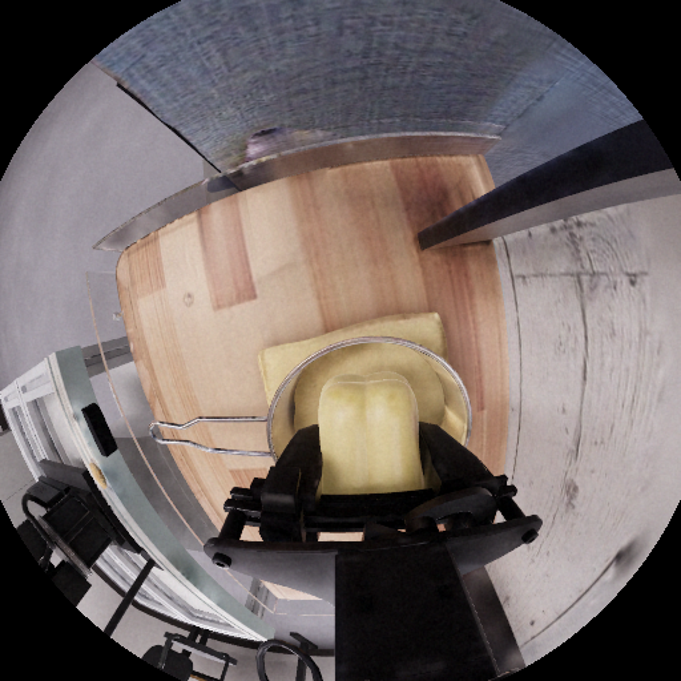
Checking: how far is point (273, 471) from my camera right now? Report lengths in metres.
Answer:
0.071 m
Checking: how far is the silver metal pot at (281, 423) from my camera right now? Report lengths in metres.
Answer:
0.128 m
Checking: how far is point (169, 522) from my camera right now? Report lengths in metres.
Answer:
0.408 m
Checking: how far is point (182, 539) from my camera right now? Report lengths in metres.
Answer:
0.419 m
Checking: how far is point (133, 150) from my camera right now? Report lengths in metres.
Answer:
0.566 m
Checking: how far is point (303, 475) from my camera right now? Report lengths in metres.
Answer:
0.074 m
